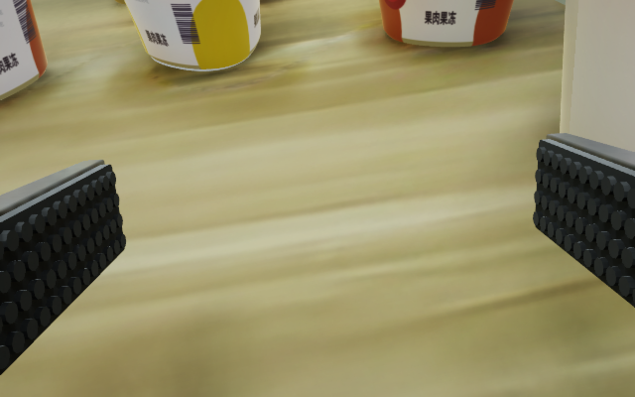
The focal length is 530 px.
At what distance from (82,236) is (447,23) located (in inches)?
8.53

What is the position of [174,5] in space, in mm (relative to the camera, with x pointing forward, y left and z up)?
(251, 68, 91)

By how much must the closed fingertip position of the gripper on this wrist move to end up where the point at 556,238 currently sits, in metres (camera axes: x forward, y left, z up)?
(-0.027, -0.046, -0.013)

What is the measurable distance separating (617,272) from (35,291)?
0.093 meters

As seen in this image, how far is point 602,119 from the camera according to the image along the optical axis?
6.23 inches

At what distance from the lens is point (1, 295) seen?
7.6 cm

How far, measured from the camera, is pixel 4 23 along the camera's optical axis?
0.844 ft

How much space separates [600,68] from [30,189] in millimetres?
147

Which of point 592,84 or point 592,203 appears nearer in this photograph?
point 592,203

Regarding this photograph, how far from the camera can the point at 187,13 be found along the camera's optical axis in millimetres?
252

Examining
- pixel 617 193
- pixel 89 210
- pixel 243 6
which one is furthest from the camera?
pixel 243 6

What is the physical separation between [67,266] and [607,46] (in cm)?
14.3

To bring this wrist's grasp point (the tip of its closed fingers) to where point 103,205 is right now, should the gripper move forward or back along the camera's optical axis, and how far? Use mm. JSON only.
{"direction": "back", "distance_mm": 25}

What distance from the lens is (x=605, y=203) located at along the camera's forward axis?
0.294 feet

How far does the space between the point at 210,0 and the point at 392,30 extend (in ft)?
0.314

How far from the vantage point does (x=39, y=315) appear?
8.4 centimetres

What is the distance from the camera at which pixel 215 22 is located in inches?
10.11

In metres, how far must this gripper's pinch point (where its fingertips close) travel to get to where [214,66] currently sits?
0.163

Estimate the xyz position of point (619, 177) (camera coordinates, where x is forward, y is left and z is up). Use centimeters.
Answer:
(8.5, -4.8, 0.3)

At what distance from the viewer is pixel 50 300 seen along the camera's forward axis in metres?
0.088

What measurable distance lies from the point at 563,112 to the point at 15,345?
17.4 cm

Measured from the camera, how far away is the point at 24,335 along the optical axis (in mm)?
80

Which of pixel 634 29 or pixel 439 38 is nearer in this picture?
pixel 634 29

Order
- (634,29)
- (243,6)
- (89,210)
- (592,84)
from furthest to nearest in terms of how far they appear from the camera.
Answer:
(243,6)
(592,84)
(634,29)
(89,210)

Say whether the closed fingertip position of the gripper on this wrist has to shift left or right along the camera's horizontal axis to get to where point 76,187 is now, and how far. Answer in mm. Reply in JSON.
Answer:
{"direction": "left", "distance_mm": 48}

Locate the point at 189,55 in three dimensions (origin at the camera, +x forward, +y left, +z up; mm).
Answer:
(271, 66, 73)
